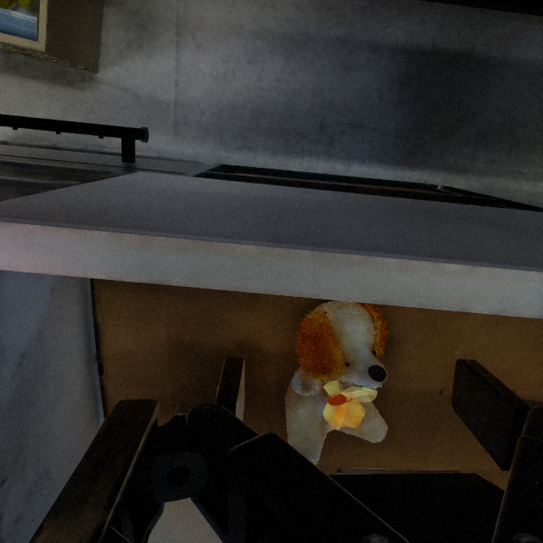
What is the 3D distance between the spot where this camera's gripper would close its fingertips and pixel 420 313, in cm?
4.3

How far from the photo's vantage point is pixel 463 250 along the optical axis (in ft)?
0.359

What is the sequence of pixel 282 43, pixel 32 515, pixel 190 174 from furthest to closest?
pixel 282 43 → pixel 190 174 → pixel 32 515

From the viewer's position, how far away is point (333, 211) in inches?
6.14

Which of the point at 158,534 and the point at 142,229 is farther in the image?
the point at 158,534

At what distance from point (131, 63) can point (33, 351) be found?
22.39 inches

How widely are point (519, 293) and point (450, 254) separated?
0.018 meters

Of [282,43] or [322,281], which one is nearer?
[322,281]

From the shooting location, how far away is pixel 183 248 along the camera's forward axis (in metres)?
0.093

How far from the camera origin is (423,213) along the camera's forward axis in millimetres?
178

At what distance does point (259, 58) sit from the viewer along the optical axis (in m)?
0.578

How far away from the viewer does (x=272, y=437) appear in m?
0.092

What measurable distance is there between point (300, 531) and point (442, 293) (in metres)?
0.060

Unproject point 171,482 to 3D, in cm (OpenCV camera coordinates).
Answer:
(-2.6, 5.5, 10.4)

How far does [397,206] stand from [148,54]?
1.744ft

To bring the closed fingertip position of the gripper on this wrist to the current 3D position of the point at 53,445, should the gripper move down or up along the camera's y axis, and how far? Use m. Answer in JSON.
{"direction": "down", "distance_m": 0.026}

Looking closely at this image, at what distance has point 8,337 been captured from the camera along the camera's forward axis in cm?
11.7

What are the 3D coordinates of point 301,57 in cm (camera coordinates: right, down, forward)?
(4.4, -31.1, 57.8)

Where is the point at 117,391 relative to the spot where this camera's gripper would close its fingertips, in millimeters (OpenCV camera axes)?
(-101, 16, 18)

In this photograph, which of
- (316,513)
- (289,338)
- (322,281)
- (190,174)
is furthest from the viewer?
(190,174)

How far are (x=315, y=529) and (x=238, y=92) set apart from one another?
0.611 meters

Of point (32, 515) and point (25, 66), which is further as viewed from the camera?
point (25, 66)

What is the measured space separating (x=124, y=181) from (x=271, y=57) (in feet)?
1.595

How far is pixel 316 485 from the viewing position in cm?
7.8

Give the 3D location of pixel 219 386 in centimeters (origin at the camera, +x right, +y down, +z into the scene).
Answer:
(-1.7, 3.7, 12.9)

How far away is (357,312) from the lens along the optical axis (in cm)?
16.7

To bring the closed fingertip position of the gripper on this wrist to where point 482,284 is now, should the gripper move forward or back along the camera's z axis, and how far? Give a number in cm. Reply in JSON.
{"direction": "back", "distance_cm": 7.2}
